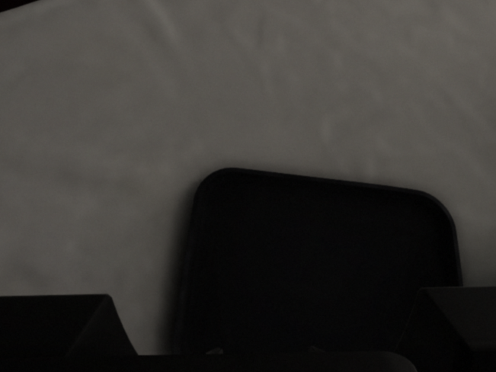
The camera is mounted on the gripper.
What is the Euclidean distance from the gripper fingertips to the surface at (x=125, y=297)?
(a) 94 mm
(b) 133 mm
b
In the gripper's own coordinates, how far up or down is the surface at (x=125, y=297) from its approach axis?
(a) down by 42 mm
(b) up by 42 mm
a
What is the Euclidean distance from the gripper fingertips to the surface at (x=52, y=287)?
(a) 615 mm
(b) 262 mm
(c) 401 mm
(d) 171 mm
d
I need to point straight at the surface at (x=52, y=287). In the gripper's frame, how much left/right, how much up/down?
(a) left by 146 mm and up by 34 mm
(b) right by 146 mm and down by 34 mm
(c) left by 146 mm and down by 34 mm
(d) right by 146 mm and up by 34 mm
c
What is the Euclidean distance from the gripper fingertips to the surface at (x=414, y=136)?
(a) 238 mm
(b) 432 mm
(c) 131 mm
a
